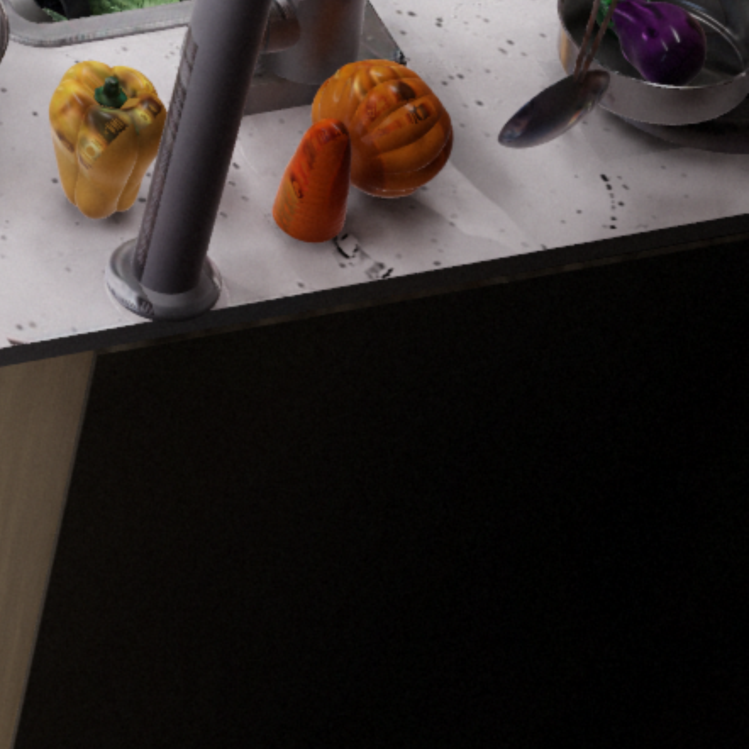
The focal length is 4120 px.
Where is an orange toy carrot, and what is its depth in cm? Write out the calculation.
Position in the image: (316, 177)
Opposite edges: (284, 171), (348, 187)
Apparent span = sqrt((348 - 284)^2 + (187 - 171)^2) = 66 px
Actual span ≈ 2.8 cm
Depth = focal length * actual span / apparent span = 4120 * 2.8 / 66 = 174.8 cm
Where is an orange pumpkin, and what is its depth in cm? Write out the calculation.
Position in the image: (368, 102)
Opposite edges: (344, 66), (423, 184)
Apparent span = sqrt((423 - 344)^2 + (184 - 66)^2) = 142 px
Actual span ≈ 6.0 cm
Depth = focal length * actual span / apparent span = 4120 * 6.0 / 142 = 174.1 cm
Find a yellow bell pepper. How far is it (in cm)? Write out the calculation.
Position in the image: (105, 138)
Opposite edges: (82, 213), (118, 66)
Apparent span = sqrt((118 - 82)^2 + (213 - 66)^2) = 151 px
Actual span ≈ 6.4 cm
Depth = focal length * actual span / apparent span = 4120 * 6.4 / 151 = 174.6 cm
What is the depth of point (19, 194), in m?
1.746
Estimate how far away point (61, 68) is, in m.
1.805
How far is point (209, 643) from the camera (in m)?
1.876
